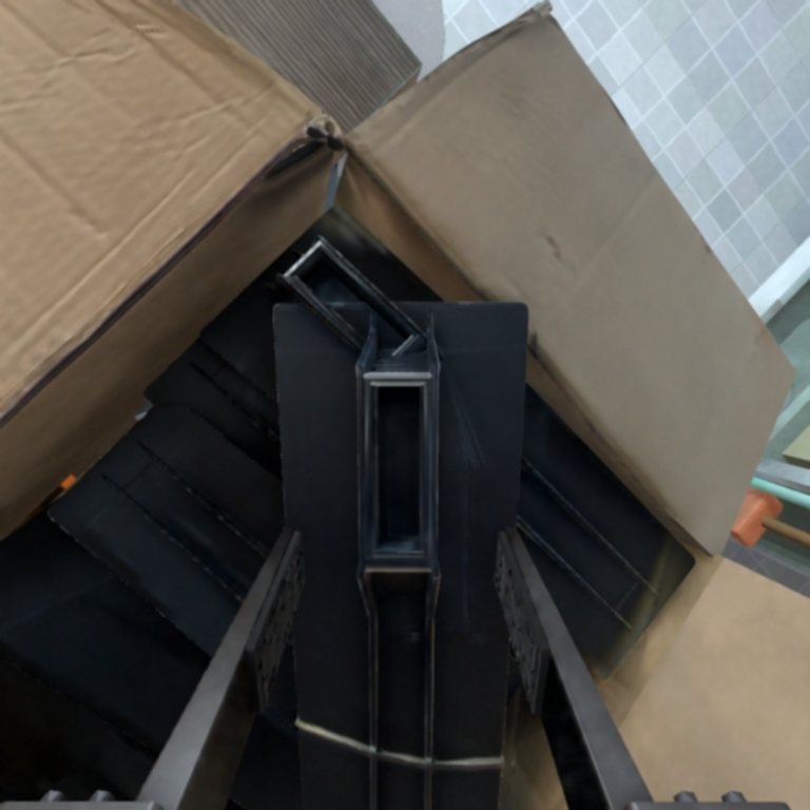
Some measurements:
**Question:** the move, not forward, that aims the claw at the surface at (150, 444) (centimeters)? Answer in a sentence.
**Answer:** Getting the TCP in line with the surface at (150, 444) takes 14.5 cm left and 0.2 cm up.

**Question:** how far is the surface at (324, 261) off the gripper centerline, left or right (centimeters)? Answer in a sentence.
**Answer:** The lateral shift required before the jaws line up with the surface at (324, 261) is 3.5 cm left.

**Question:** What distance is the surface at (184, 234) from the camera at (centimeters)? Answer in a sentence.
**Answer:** Seen from the camera, the surface at (184, 234) lies at a depth of 18.6 cm.

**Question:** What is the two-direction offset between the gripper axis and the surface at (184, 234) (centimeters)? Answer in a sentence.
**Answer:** The in-plane displacement between the gripper axis and the surface at (184, 234) amounts to 9.1 cm left and 11.3 cm up.

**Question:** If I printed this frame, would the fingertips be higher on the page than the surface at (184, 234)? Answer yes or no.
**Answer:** No.

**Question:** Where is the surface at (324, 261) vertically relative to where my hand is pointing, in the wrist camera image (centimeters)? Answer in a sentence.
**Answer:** In the gripper's frame, the surface at (324, 261)'s up/down displacement from the approach line is 10.3 cm up.

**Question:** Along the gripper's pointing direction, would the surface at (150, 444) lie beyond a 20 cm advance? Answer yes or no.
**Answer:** no

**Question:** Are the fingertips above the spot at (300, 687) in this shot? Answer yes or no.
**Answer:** Yes.

